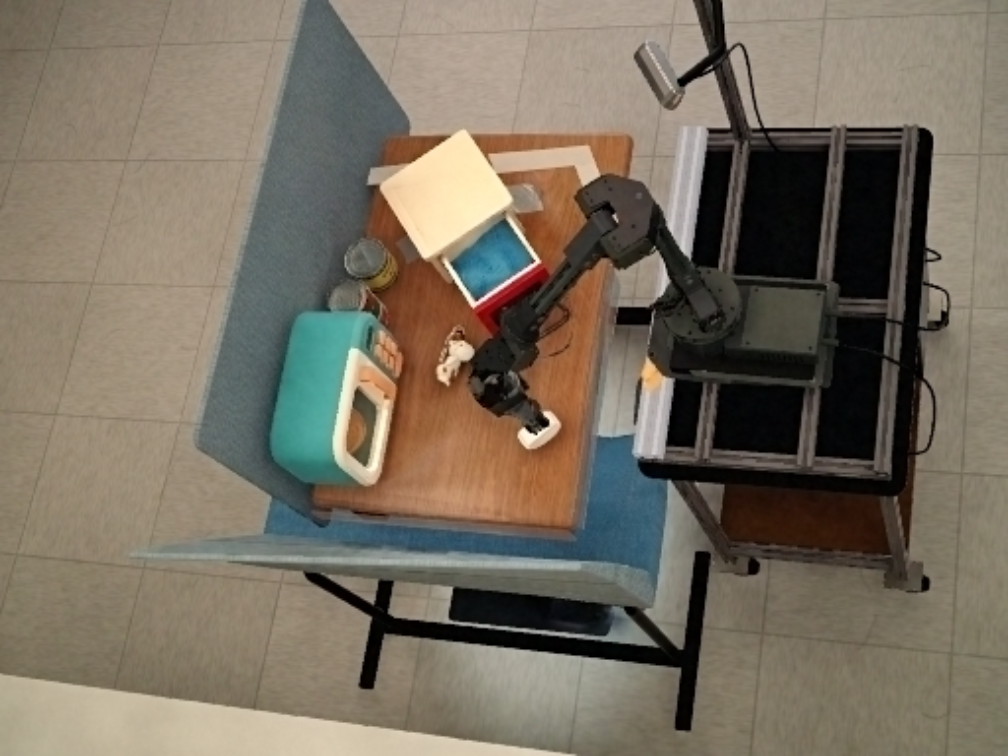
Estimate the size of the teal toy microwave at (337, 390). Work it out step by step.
True size: about 23.9 cm
Endpoints: (319, 483), (353, 311)
Apparent size = sqrt((353 - 319)^2 + (483 - 311)^2) = 175 px
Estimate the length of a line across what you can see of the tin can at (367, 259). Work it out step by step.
True size: about 8.3 cm
Endpoints: (352, 244), (393, 285)
Apparent size = sqrt((393 - 352)^2 + (285 - 244)^2) = 58 px
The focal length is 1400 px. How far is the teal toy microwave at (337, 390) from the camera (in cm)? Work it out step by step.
Depth = focal length * true size / apparent size = 1400 * 23.9 / 175 = 191.2 cm
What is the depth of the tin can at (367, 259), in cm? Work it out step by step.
Depth = focal length * true size / apparent size = 1400 * 8.3 / 58 = 200.3 cm
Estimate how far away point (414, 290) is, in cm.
203.9
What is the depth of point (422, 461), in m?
1.936
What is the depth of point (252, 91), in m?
3.138
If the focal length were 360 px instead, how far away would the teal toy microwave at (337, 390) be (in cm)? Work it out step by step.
Depth = focal length * true size / apparent size = 360 * 23.9 / 175 = 49.2 cm
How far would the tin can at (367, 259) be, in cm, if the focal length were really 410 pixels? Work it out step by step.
Depth = focal length * true size / apparent size = 410 * 8.3 / 58 = 58.7 cm
